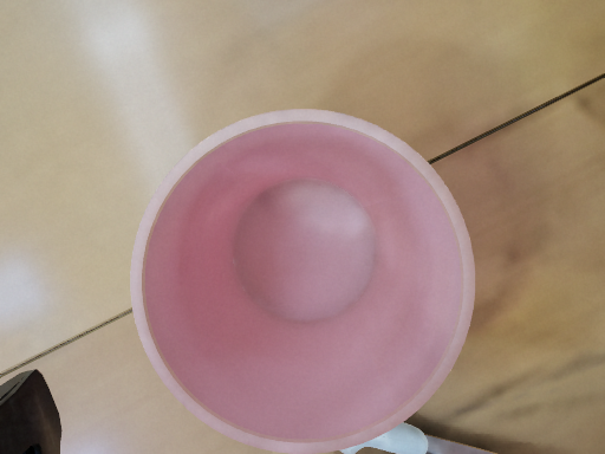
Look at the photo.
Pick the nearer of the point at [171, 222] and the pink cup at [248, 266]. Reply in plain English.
In the depth comparison of the point at [171, 222] and the pink cup at [248, 266], the closer one is the point at [171, 222].
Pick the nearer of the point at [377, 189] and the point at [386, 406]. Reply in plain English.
In the depth comparison of the point at [377, 189] and the point at [386, 406], the closer one is the point at [386, 406].
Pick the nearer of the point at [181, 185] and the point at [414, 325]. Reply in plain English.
In the depth comparison of the point at [181, 185] and the point at [414, 325], the closer one is the point at [181, 185].
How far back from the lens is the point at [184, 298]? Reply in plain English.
Relative to the camera, the point at [184, 298] sits at a depth of 162 millimetres.
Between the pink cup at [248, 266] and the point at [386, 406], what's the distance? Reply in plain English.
The pink cup at [248, 266] and the point at [386, 406] sit about 104 millimetres from each other.
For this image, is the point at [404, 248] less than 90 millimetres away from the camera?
Nope.
